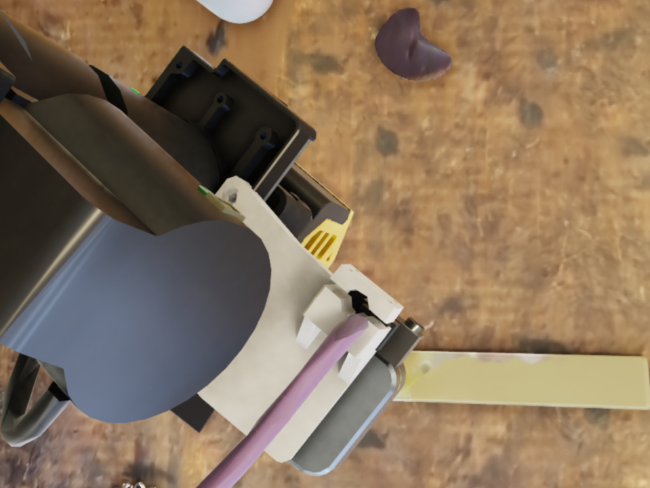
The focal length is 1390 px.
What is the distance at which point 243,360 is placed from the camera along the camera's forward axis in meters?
0.403

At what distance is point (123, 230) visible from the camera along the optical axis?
29.0 cm

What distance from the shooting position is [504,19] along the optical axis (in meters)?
0.540

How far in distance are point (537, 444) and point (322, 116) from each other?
155 mm

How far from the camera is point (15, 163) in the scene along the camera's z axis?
0.973 feet

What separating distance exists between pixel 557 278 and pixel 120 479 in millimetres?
197

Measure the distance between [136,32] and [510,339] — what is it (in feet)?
0.671

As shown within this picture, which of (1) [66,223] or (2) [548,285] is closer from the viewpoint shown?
(1) [66,223]

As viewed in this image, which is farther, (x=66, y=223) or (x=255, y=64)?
(x=255, y=64)

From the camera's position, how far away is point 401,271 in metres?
0.543

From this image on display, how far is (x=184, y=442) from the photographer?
565 mm

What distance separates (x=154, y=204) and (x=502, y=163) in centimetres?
25.3

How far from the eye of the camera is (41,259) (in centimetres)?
28.6

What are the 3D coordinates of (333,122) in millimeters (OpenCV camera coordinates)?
(4, -49, 557)

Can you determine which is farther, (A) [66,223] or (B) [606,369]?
(B) [606,369]

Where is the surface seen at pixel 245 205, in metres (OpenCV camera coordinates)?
(-0.024, -0.012, 0.413)

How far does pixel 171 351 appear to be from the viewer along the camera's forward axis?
0.323 metres
